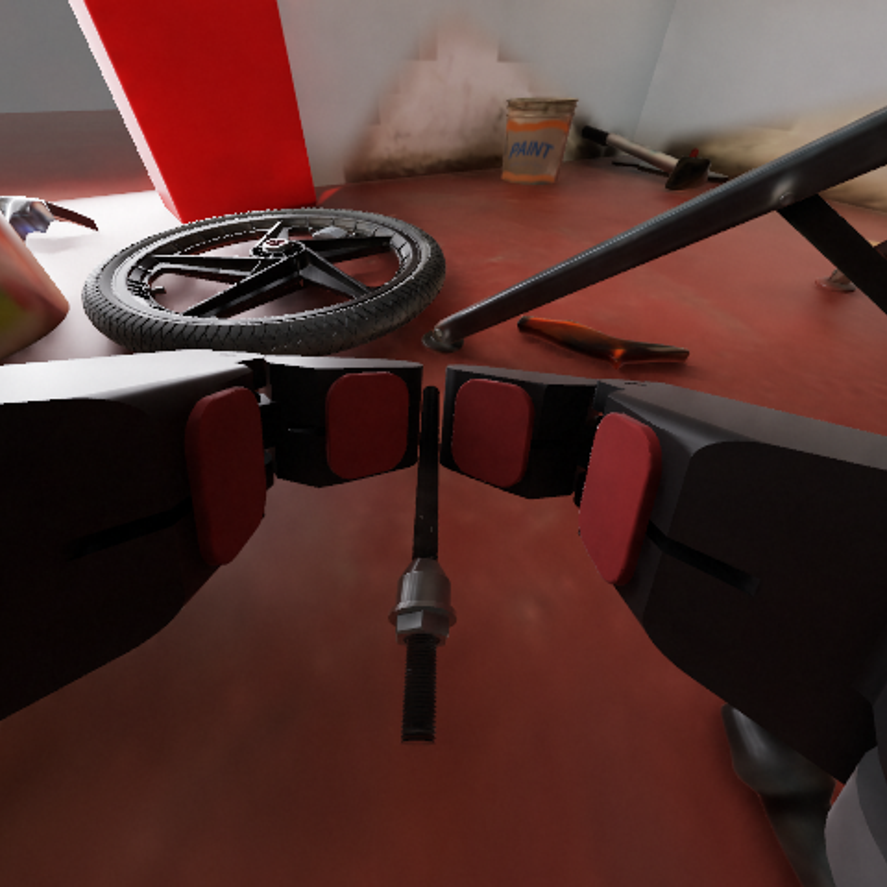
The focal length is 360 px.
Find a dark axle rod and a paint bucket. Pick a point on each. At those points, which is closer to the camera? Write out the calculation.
Dark axle rod: at (429, 618), depth ≈ 9.7 cm
Paint bucket: at (534, 150), depth ≈ 103.7 cm
Depths: 9.7 < 103.7
Closer: dark axle rod
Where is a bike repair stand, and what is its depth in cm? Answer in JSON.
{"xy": [860, 145], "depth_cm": 21.0}
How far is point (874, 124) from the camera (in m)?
0.203
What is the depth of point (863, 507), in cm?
4.2
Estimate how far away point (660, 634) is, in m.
0.064
